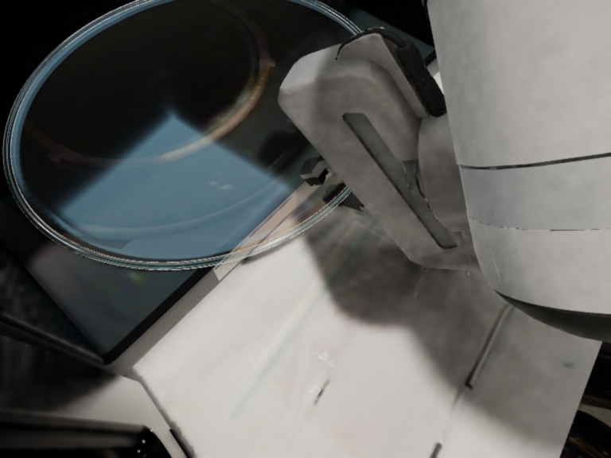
Tell me the distance from the viewpoint to the point at (539, 106). Reply in plain English. About 4.3in.
Let me know the depth of the point at (49, 452). Reply in plain English. Around 6.7in.
Which is farther out, the point at (351, 269) or the point at (467, 127)? Reply in plain English. Farther: the point at (351, 269)
Determine whether the point at (363, 184) or the point at (547, 224) is closer to the camera. Reply in plain English. Should be the point at (547, 224).
Depth estimate for the point at (548, 412), please. Reply in plain English. It's roughly 12.9in from the lens.
